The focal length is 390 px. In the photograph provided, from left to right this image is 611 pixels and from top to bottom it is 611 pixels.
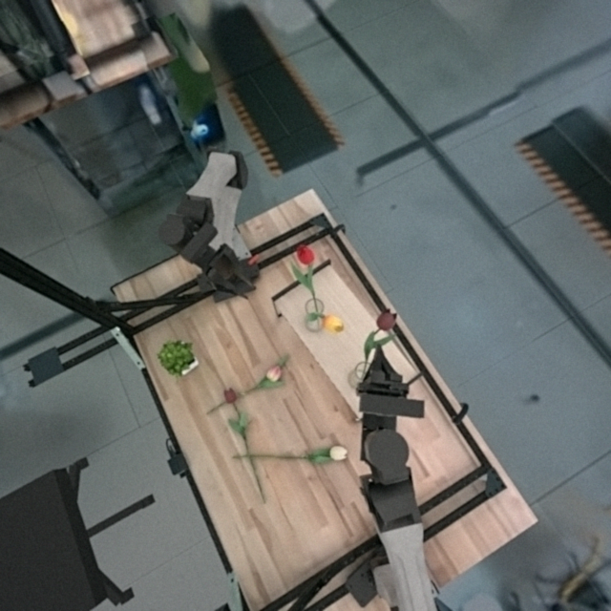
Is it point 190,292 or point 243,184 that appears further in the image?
point 190,292

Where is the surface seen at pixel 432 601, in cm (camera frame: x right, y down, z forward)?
(18.7, 43.6, 56.8)

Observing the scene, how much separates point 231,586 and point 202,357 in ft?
2.012

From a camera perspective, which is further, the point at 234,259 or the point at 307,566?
the point at 307,566

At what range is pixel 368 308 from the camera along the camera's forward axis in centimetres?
124.5

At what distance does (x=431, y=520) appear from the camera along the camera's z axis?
1052 mm

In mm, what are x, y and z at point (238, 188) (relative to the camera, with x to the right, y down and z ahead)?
(-190, -330, 1091)

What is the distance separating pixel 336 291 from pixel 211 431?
0.550 m

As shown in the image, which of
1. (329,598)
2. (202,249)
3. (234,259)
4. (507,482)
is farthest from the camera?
(507,482)

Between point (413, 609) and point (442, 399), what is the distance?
0.641 metres

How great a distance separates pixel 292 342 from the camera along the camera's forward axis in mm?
1216

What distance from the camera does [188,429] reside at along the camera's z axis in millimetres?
1141

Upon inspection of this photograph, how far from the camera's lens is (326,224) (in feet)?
4.319

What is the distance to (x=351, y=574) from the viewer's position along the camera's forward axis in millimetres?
1000

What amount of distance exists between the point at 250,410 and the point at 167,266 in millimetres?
558

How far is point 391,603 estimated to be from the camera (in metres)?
0.700

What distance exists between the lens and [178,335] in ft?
4.039
